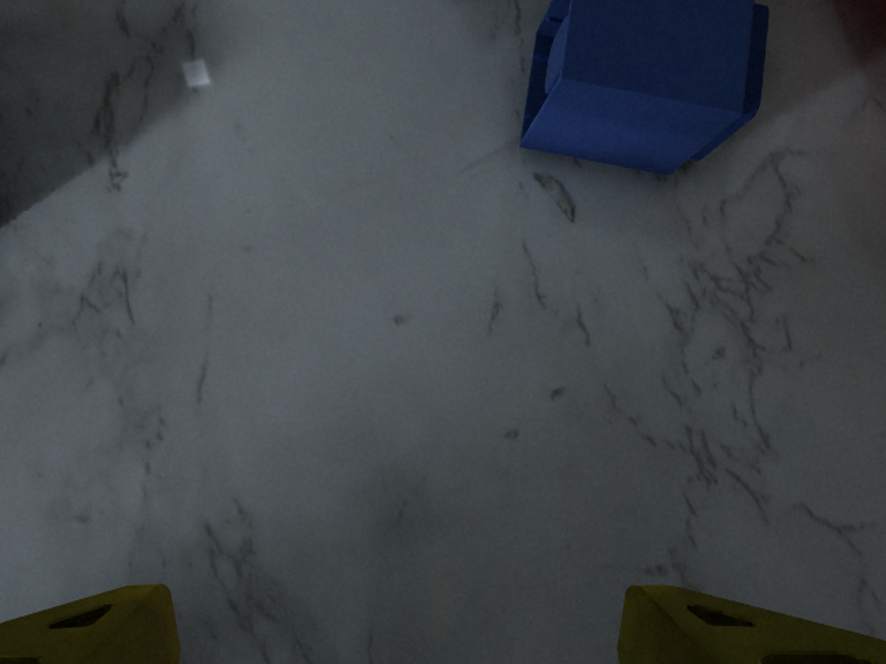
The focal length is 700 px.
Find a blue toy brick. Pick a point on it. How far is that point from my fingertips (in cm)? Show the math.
Where the fingertips would meet: pixel (396, 600), depth ≈ 9.7 cm
Blue toy brick: pixel (694, 70), depth ≈ 14.4 cm
Forward = object depth - fingertip depth = 14.4 - 9.7 = 4.7 cm
Right of the fingertips ≈ 6.3 cm
Down from the fingertips ≈ -9.3 cm
Distance = sqrt(forward^2 + right^2 + down^2) = sqrt(4.7^2 + 6.3^2 + (-9.3)^2) = 12.2 cm
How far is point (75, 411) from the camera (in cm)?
15.9
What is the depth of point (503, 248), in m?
0.169
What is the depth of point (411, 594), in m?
0.158
